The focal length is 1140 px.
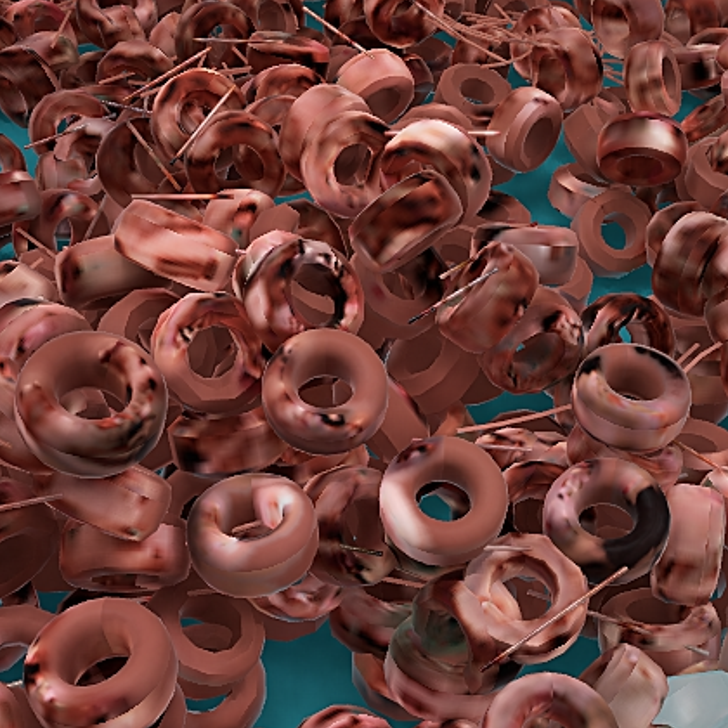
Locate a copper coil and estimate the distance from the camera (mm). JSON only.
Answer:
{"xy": [441, 167], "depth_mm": 266}

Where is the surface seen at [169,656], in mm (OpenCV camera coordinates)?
(-35, 53, 207)

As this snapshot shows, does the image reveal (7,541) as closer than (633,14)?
Yes

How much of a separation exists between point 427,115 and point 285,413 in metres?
0.162

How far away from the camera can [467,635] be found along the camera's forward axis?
0.228 metres

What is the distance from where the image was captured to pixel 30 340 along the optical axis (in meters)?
0.224

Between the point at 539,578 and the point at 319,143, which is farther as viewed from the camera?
the point at 319,143

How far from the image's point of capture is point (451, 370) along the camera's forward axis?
0.930ft

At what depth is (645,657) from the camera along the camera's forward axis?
230 mm

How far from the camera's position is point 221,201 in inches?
11.41

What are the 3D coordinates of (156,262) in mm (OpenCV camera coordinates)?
(-44, -21, 247)

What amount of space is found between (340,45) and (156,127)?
110 mm

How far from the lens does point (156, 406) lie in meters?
0.207

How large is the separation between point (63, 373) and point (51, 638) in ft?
0.158

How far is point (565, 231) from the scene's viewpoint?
0.280 meters

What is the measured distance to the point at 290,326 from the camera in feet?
0.798

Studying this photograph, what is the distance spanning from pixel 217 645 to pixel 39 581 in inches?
1.78

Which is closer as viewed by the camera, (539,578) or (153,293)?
(539,578)
